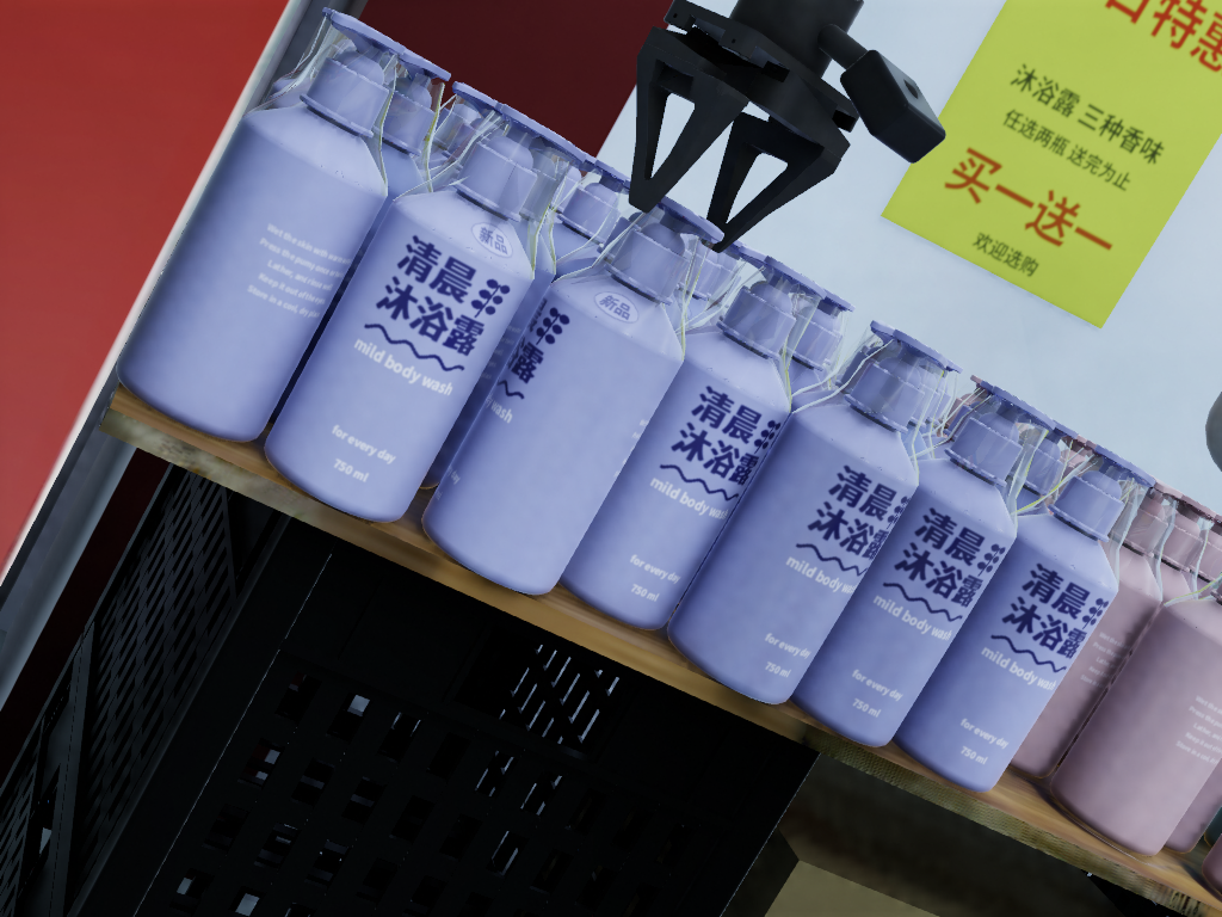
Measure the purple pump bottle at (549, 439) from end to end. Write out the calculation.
Actual size ≈ 21.7 cm
Edges: (474, 571), (683, 205)
Size in pixels = √((683 - 474)² + (571 - 205)²) = 421 px
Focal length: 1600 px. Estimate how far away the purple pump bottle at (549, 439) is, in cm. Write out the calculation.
Depth = focal length · actual size / size in pixels = 1600 · 21.7 / 421 = 82.5 cm
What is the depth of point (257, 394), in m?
0.805
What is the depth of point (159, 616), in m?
1.074
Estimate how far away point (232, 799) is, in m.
0.865
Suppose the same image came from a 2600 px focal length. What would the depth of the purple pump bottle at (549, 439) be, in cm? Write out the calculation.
Depth = focal length · actual size / size in pixels = 2600 · 21.7 / 421 = 134.0 cm
